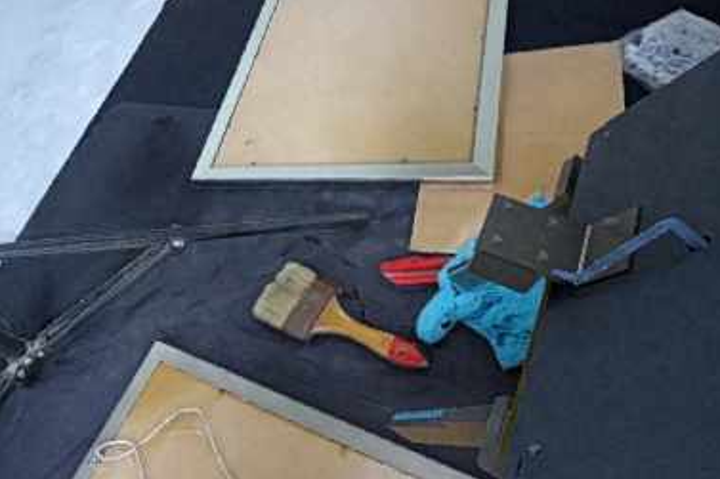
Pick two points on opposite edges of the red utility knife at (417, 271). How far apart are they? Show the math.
Actual size ≈ 6.4 cm
Endpoints: (380, 271), (439, 271)
Apparent size = 439 − 380 = 59 px
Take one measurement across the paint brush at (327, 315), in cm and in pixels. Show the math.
Actual size ≈ 20.3 cm
Endpoints: (265, 284), (427, 365)
Apparent size = √((427 − 265)² + (365 − 284)²) = 181 px
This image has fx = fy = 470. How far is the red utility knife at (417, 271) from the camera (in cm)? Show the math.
Depth = focal length × actual size ÷ apparent size = 470 × 6.4 ÷ 59 = 51.0 cm
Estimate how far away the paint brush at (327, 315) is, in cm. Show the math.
Depth = focal length × actual size ÷ apparent size = 470 × 20.3 ÷ 181 = 52.7 cm
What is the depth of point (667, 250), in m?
0.133
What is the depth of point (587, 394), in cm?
12.9
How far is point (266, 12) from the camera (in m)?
0.829
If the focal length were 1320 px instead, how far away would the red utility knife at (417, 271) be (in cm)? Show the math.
Depth = focal length × actual size ÷ apparent size = 1320 × 6.4 ÷ 59 = 143.2 cm
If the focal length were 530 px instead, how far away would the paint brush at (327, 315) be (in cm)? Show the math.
Depth = focal length × actual size ÷ apparent size = 530 × 20.3 ÷ 181 = 59.4 cm
